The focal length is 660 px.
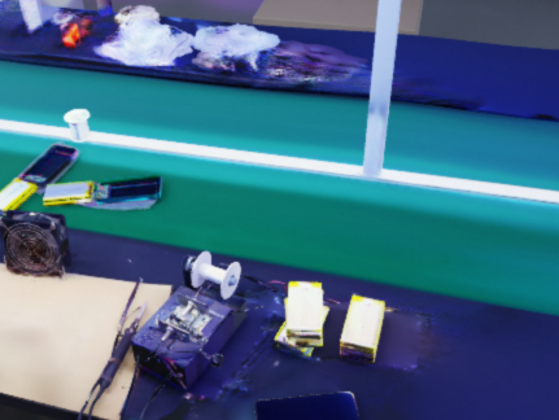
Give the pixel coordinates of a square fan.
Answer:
[29,239]

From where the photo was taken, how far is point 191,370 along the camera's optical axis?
1.111m

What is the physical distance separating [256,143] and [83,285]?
61.4 cm

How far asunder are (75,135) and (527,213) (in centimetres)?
110.9

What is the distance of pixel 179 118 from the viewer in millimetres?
1807

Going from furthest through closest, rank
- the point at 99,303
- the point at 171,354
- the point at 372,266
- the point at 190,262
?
the point at 372,266 > the point at 99,303 > the point at 190,262 > the point at 171,354

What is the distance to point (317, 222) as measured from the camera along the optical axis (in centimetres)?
147.2

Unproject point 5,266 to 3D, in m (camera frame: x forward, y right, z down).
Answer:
(1.332, -0.563, 0.116)

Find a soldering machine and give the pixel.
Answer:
[202, 309]

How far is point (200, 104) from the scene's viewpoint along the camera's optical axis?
1.865m

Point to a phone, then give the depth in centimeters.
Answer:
(345, 415), 108.9 centimeters

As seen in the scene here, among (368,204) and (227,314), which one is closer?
(227,314)

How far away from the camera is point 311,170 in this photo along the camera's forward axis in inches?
63.05

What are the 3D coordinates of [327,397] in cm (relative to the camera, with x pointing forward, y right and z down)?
(111.4, 7.8, 31.0)

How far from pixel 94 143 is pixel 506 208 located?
102.6 cm

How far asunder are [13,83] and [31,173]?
0.508 m

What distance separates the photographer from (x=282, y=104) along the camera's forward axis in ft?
6.105

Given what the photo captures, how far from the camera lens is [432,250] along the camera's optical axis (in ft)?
4.603

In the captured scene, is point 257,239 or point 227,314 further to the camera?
point 257,239

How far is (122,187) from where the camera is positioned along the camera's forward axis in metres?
1.560
